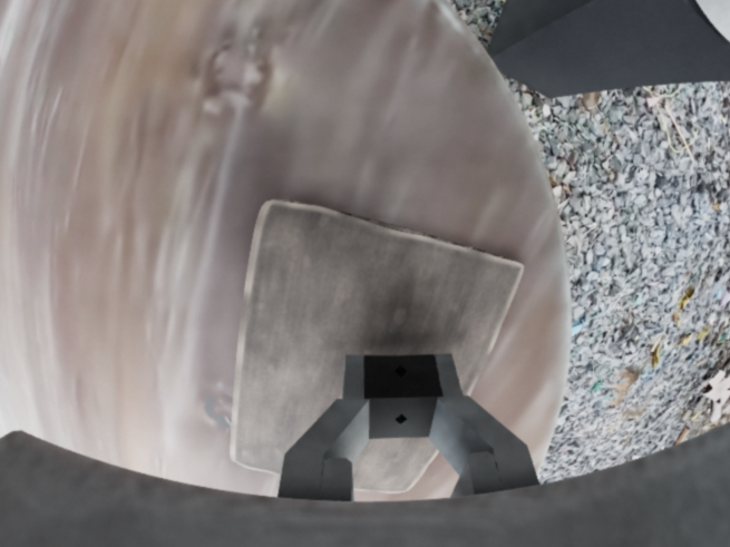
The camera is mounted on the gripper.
Q1. Taking 0.5 m as the threshold, is pixel (711, 333) beyond it from the camera? (yes/no)
A1. yes

Q2. is the camera less than 0.2 m away from pixel (270, 328)
(yes/no)
A2. yes

Q3. Say the depth of pixel (114, 5). I need it in m.
A3. ~0.071 m

Q4. Distance of pixel (556, 193) from the lens in m?
A4. ~0.609 m

Q5. Calculate the distance from pixel (556, 193) to pixel (320, 78). I need it in m.
A5. ~0.652 m

Q6. Compute the depth of pixel (9, 211) in camera coordinates. I need it in m.
A6. ~0.094 m

Q7. So how far is pixel (9, 211) from pixel (420, 204) in m?
A7. ~0.155 m

